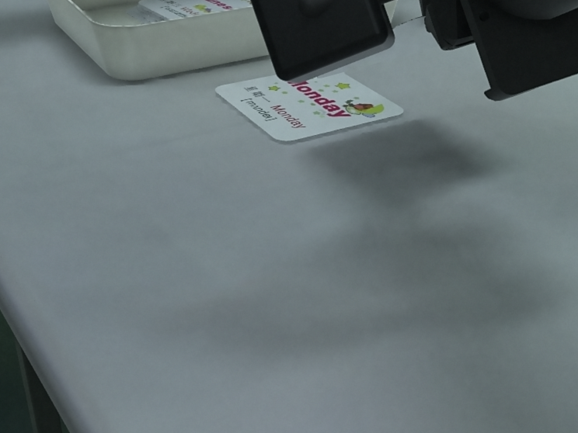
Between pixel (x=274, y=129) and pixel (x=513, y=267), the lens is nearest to pixel (x=513, y=267).
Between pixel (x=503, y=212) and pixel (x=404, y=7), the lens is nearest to pixel (x=503, y=212).
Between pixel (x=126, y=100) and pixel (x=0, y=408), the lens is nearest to pixel (x=126, y=100).
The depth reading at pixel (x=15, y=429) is 49 inches.
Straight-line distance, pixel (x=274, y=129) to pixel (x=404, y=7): 12 inches.
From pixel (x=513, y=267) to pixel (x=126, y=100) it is 11 inches.
